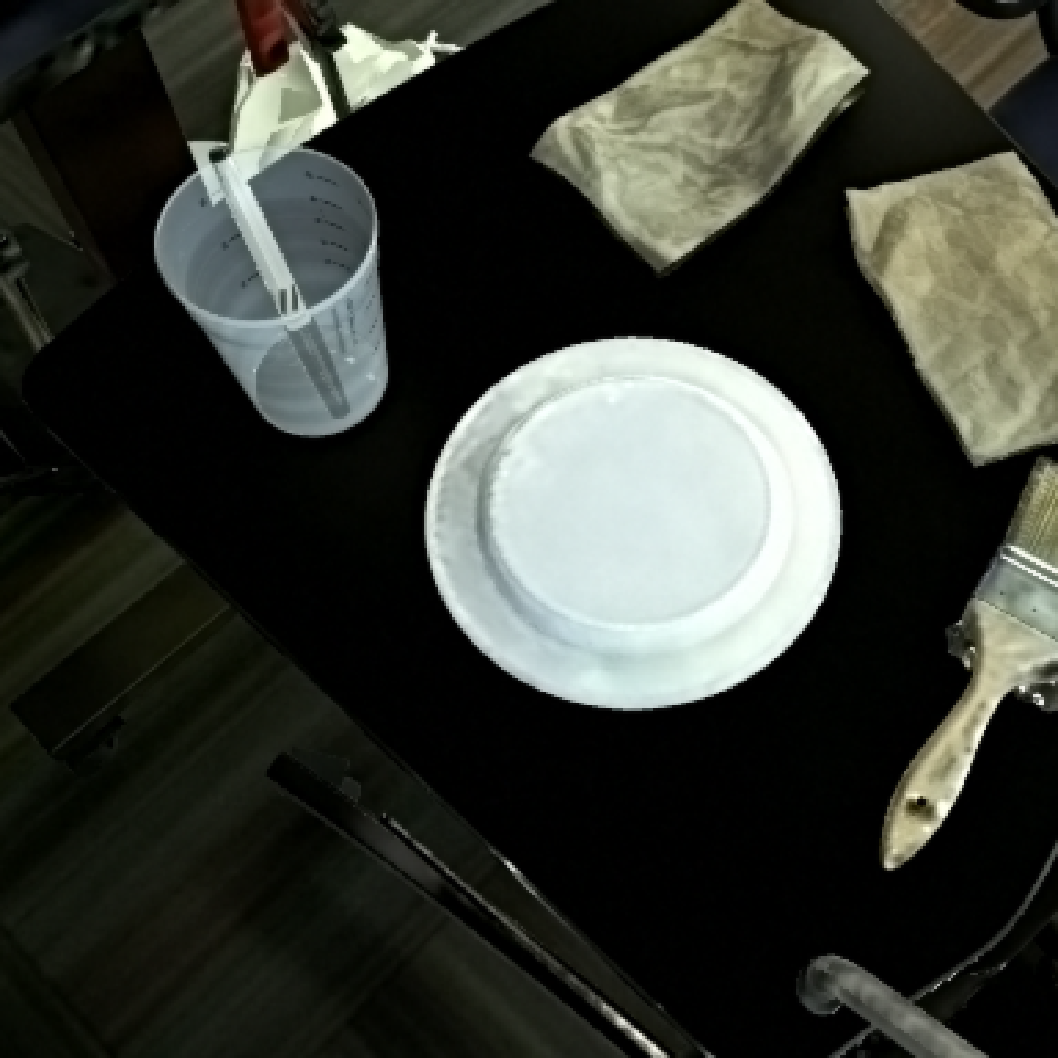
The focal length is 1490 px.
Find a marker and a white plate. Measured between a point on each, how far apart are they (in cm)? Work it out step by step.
Marker: at (271, 271), depth ≈ 65.5 cm
White plate: at (651, 453), depth ≈ 68.6 cm
Gap across the image ≈ 18.5 cm
Depth gap = 68.6 − 65.5 = 3.1 cm
Straight-line distance = √(gap across the image² + depth gap²) = √(18.5² + 3.1²) = 18.8 cm
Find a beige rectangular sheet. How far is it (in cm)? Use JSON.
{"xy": [996, 318], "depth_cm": 72.8}
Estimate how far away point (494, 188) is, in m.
0.77
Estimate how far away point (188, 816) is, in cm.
133.7
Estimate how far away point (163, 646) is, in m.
1.29
